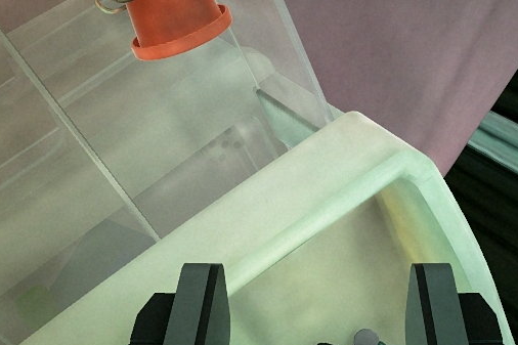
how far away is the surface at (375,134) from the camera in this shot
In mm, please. 189 millimeters
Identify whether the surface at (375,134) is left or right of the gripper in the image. right
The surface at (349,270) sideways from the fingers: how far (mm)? right: 9 millimeters
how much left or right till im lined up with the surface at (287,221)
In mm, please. left: 8 millimeters
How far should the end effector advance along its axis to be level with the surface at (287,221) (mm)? 44 millimeters
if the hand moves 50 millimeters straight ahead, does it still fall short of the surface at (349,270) yep
